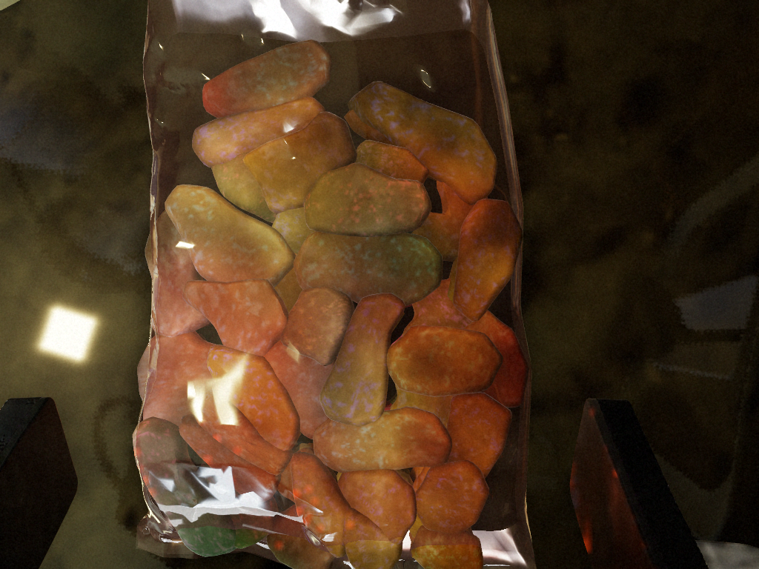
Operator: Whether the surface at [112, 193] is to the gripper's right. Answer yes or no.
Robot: no
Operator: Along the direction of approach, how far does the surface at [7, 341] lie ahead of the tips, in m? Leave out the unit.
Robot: 0.028
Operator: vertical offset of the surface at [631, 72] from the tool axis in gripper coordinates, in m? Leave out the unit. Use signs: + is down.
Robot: -0.041
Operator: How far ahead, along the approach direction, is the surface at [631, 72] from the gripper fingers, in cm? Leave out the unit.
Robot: 6.2
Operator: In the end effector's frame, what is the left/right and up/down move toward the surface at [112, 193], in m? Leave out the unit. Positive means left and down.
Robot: (0.051, -0.018)
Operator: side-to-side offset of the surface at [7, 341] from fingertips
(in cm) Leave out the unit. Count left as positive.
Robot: 7.3
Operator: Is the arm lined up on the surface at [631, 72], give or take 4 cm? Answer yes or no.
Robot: no
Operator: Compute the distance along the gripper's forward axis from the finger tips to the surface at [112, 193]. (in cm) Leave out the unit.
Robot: 4.7
